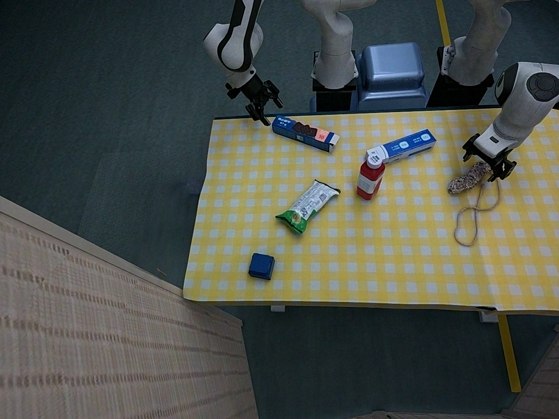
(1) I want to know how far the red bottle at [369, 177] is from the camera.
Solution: 95.8 centimetres
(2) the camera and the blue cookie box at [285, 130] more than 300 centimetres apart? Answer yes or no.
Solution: No
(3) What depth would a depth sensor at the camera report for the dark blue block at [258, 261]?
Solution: 96.5 centimetres
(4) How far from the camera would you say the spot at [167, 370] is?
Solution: 73.6 centimetres
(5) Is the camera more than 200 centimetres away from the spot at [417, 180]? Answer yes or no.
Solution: No
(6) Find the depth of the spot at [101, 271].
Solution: 64.2 centimetres
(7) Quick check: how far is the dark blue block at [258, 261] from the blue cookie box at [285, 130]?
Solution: 50.5 centimetres
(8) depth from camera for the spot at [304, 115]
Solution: 127.2 centimetres
